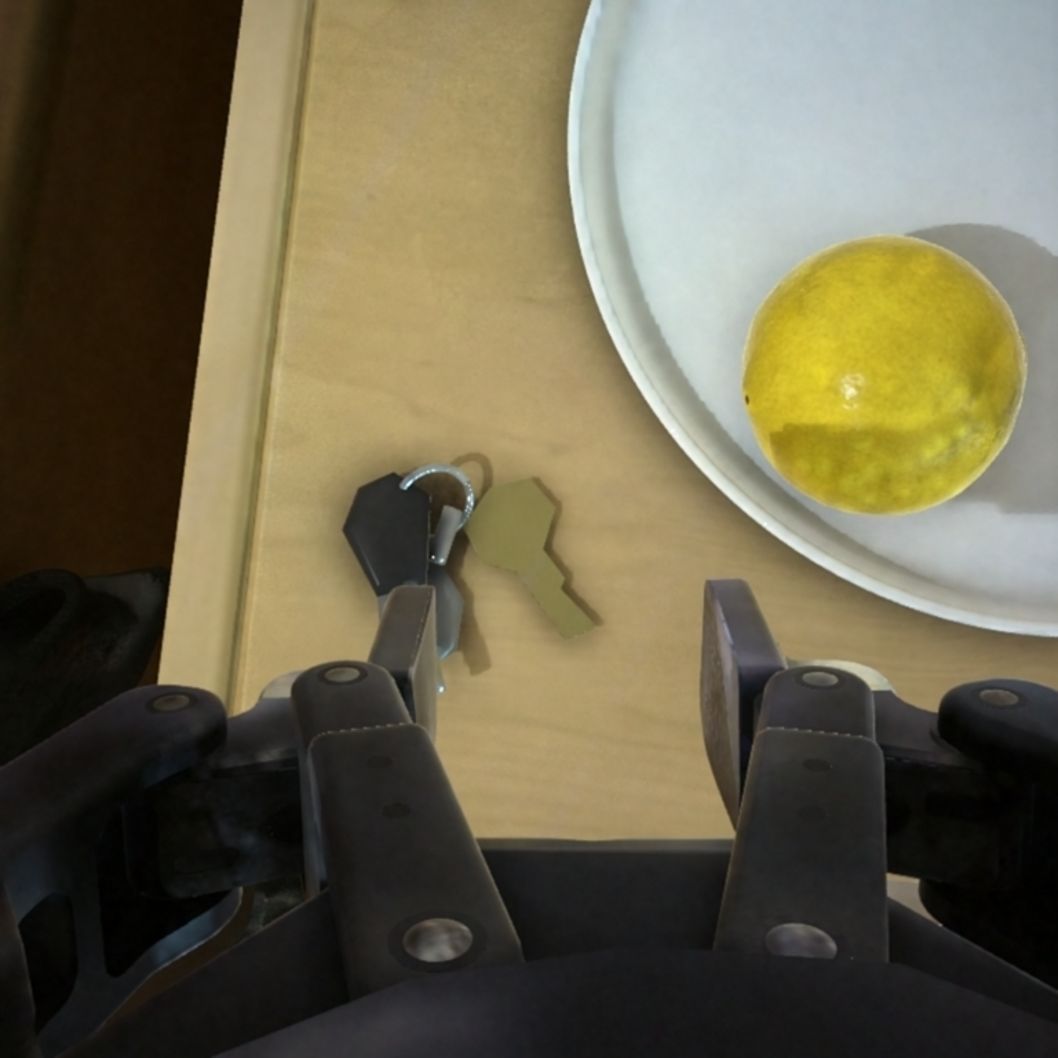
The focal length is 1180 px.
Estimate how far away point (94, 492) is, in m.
0.476
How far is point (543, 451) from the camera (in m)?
0.330
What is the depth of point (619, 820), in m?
0.317
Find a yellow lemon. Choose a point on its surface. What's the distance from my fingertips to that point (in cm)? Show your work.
Where the fingertips would meet: pixel (567, 645), depth ~ 18.4 cm
Yellow lemon: pixel (876, 385), depth ~ 26.4 cm
Forward = object depth - fingertip depth = 26.4 - 18.4 = 8.0 cm
Right of the fingertips ~ 7.2 cm
Down from the fingertips ~ -5.0 cm
Distance = sqrt(forward**2 + right**2 + down**2) = sqrt(8.0**2 + 7.2**2 + (-5.0)**2) = 11.9 cm
